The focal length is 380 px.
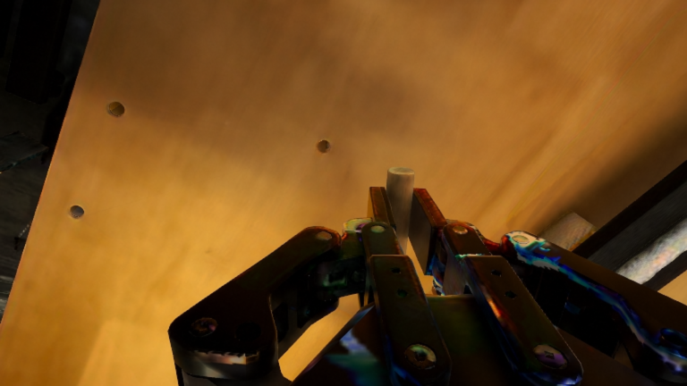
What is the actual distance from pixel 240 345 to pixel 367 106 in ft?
0.651

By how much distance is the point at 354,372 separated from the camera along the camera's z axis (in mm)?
75

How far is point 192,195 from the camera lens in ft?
0.862

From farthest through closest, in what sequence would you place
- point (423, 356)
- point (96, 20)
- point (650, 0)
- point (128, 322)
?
point (128, 322) → point (650, 0) → point (96, 20) → point (423, 356)

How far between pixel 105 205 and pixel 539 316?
0.893ft

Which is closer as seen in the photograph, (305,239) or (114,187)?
(305,239)

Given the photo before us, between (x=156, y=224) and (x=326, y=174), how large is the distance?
0.126m

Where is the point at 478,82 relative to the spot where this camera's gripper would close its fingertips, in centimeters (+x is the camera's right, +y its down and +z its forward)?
(6.6, -8.1, 8.1)

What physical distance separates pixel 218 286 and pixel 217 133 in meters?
0.123

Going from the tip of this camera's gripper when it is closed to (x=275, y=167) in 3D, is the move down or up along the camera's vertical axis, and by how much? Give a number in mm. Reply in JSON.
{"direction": "up", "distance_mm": 24}

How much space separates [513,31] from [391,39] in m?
0.079

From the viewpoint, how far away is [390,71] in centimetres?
24.4

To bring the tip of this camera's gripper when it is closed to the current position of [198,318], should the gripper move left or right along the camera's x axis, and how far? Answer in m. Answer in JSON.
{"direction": "left", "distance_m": 0.056}

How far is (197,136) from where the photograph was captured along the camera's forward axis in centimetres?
24.7

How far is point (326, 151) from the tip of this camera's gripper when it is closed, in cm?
10.4

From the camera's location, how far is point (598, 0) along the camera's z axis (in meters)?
0.240

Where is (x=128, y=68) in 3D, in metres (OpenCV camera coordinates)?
(-0.129, -0.075, 0.226)

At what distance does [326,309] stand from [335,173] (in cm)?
15.4

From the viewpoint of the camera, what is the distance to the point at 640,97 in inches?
10.60

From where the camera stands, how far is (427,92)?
0.825 feet

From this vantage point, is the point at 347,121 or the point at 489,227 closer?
the point at 347,121

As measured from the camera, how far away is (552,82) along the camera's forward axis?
0.846 feet

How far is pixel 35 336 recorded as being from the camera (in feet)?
0.968

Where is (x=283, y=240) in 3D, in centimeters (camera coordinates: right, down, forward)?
(-4.6, 3.6, 28.5)

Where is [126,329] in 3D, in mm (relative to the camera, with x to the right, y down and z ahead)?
(-174, 109, 301)

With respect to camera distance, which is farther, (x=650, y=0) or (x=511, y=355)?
(x=650, y=0)

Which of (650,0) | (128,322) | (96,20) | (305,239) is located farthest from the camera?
(128,322)
